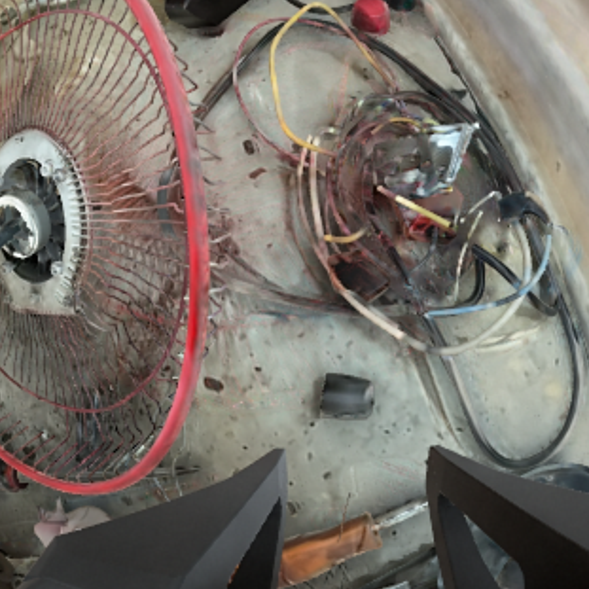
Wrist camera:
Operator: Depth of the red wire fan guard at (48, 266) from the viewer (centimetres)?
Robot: 22.1cm
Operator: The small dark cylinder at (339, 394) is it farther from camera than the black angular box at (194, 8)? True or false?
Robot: false
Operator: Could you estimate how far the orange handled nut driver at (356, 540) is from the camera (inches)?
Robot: 7.6in
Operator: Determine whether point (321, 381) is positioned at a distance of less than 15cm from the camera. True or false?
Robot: false
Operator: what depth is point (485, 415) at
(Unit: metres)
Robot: 0.214m
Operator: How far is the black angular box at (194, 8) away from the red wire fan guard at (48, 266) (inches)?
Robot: 7.7in
